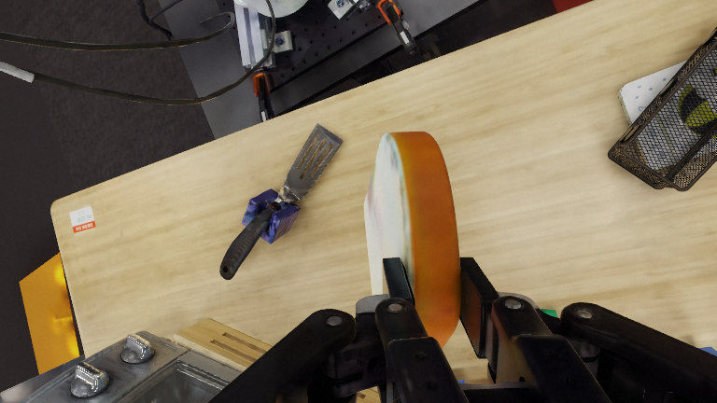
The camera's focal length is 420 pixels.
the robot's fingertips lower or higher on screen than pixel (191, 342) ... higher
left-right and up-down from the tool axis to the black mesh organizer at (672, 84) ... right 25 cm, up 8 cm
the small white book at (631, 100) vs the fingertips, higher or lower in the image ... higher
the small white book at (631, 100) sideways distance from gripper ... right 24 cm
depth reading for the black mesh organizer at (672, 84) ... 37 cm
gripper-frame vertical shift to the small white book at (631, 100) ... up 6 cm
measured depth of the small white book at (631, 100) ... 41 cm
